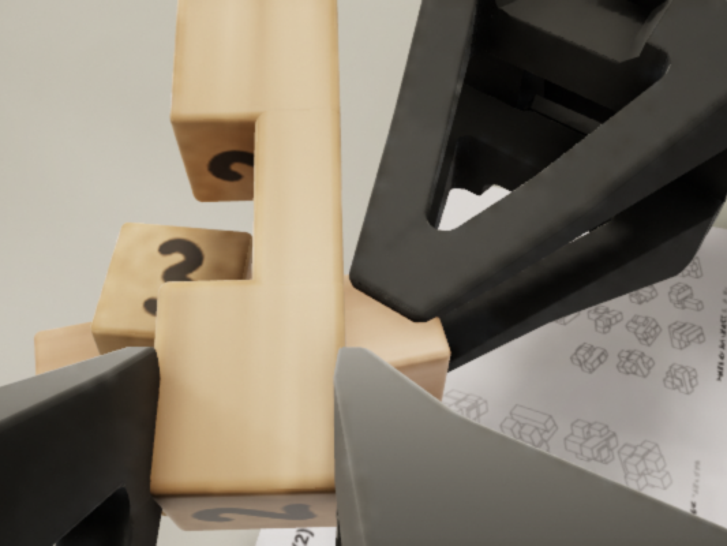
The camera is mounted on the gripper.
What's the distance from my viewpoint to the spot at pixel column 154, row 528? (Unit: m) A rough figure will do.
0.09 m.
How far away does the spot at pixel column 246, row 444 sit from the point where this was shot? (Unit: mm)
88 mm, roughly.
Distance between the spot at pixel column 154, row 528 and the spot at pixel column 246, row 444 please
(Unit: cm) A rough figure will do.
1 cm
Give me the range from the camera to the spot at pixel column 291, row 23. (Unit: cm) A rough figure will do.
I'd estimate 11 cm.
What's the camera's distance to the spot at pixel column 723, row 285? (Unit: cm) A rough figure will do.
The depth is 38 cm.
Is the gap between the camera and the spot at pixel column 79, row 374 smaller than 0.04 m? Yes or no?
no
